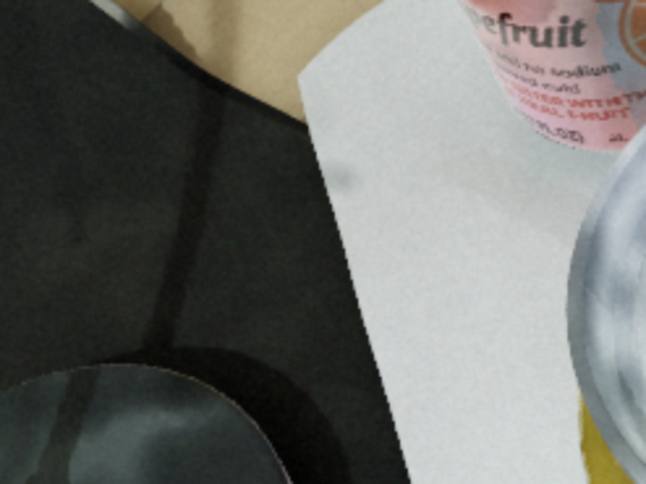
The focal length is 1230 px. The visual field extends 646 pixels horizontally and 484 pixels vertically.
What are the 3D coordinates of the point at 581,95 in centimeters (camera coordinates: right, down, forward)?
(5.3, -3.0, 25.1)

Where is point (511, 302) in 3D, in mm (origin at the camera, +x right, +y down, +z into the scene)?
(40, 13, 263)

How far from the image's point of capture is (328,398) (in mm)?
274

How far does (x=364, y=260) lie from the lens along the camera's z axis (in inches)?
11.05

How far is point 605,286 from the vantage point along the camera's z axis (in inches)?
4.35

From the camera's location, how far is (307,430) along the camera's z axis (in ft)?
0.890

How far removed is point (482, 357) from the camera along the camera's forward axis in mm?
257

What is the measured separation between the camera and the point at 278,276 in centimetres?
30.1

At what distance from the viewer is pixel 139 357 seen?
306 millimetres

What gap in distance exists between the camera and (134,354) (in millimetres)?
307

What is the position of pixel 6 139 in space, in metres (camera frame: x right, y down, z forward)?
(-0.083, -0.028, 0.357)

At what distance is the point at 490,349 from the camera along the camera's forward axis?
0.258 metres
